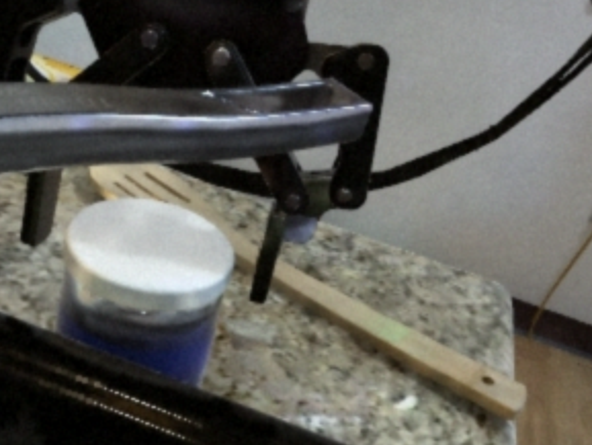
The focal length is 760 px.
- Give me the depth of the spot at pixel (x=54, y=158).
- 16cm
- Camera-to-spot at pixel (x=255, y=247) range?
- 46cm
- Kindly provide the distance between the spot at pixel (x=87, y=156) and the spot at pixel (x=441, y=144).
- 188cm
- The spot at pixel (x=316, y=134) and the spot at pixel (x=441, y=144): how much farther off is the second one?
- 179cm
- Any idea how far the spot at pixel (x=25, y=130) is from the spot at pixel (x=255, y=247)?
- 31cm
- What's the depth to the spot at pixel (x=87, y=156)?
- 16cm
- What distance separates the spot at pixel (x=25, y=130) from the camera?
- 15cm
